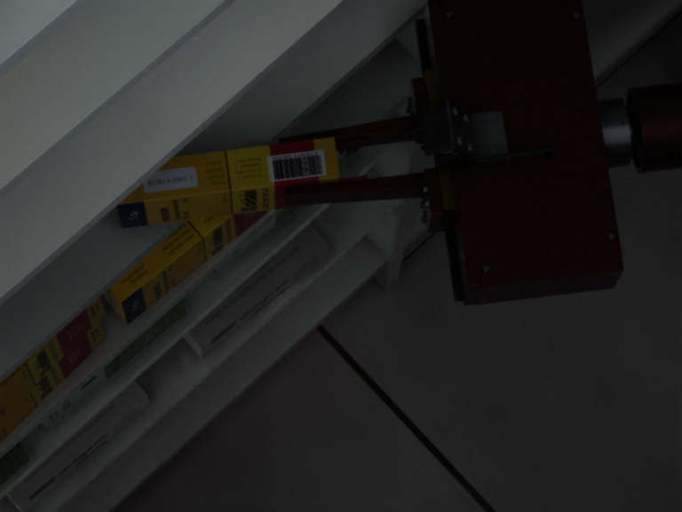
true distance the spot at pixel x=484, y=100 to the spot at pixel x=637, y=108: 0.08 m
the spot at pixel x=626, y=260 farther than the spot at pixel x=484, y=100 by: 0.83 m
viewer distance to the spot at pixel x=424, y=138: 1.40 m
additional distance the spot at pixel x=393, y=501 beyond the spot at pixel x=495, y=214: 0.79 m
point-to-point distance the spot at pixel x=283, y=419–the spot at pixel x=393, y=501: 0.11 m
